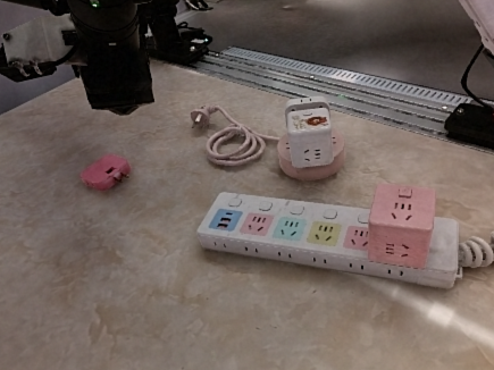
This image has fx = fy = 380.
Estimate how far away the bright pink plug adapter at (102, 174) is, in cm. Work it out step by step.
Physical size: about 7.2 cm
Endpoints: (85, 183), (128, 161)
Size in pixels = sqrt((128 - 85)^2 + (183 - 161)^2) = 48 px
Distance = focal length * physical size / size in pixels = 380 * 7.2 / 48 = 57.0 cm
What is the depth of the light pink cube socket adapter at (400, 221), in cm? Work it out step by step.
Physical size: about 8.1 cm
Endpoints: (395, 264), (406, 186)
Size in pixels = sqrt((406 - 395)^2 + (264 - 186)^2) = 79 px
Distance = focal length * physical size / size in pixels = 380 * 8.1 / 79 = 39.0 cm
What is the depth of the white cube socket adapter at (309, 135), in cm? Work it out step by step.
Physical size: about 7.4 cm
Endpoints: (307, 110), (313, 165)
Size in pixels = sqrt((313 - 307)^2 + (165 - 110)^2) = 55 px
Distance = focal length * physical size / size in pixels = 380 * 7.4 / 55 = 51.1 cm
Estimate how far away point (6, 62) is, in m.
0.383
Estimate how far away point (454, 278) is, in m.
0.397
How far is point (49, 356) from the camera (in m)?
0.407
